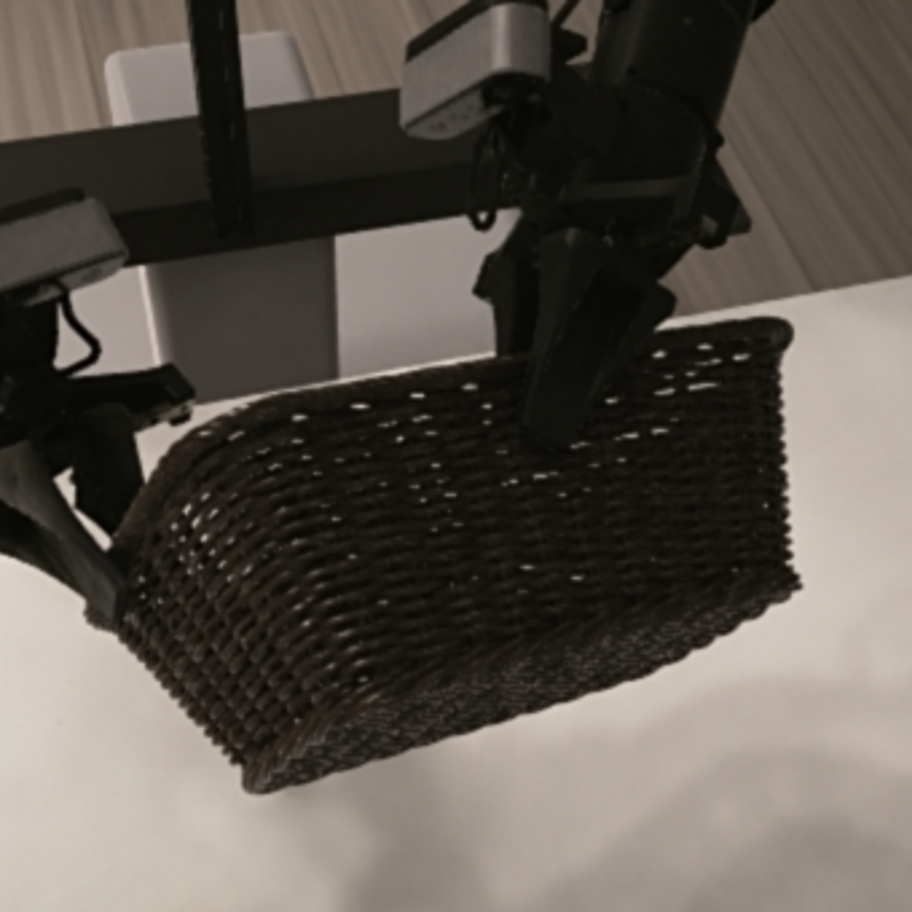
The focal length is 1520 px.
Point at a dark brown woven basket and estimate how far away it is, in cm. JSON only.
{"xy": [237, 663], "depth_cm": 56.4}
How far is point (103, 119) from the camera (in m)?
2.365
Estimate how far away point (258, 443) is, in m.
0.521
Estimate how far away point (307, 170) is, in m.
1.136
